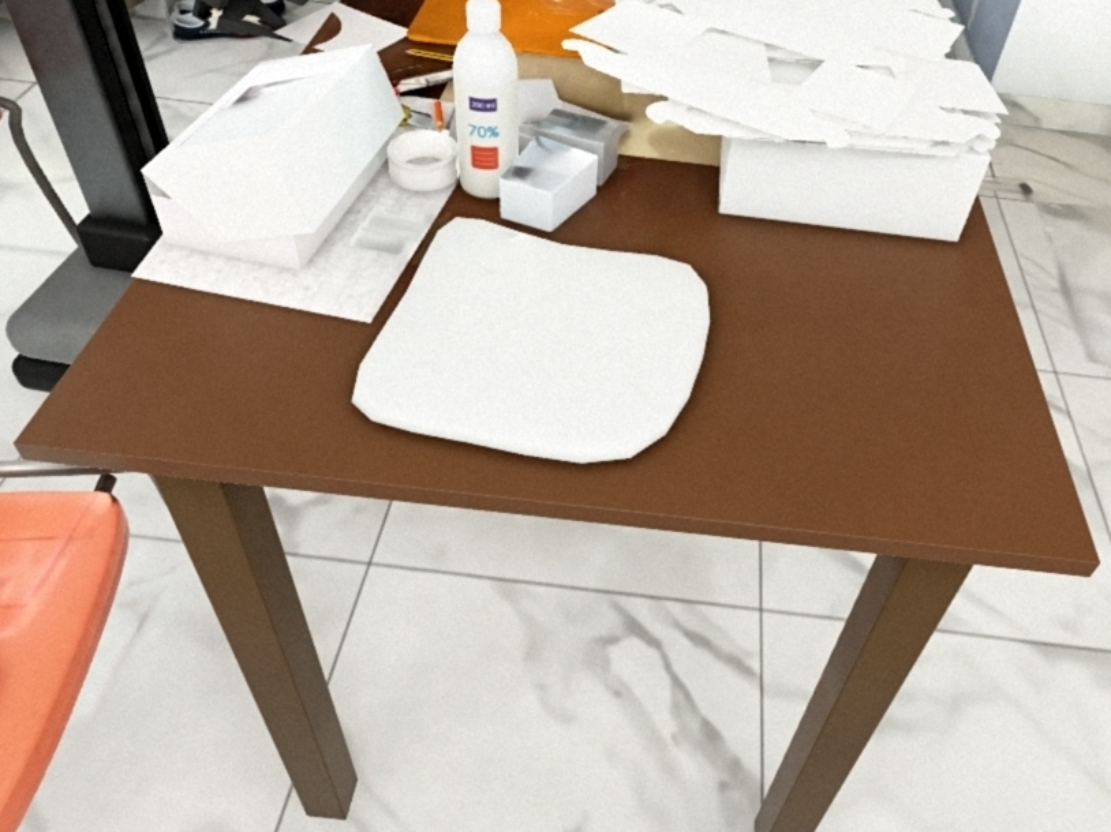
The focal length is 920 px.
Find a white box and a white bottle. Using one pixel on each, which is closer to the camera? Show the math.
White box: at (302, 139), depth: about 70.4 cm
White bottle: at (496, 142), depth: about 80.2 cm
Depths: 70.4 < 80.2
Answer: white box
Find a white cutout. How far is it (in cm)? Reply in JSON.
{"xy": [972, 83], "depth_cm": 88.2}
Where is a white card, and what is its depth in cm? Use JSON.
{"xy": [362, 25], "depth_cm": 106.2}
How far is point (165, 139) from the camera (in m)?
1.493
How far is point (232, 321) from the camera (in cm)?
70.3
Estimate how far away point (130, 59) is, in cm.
138.9
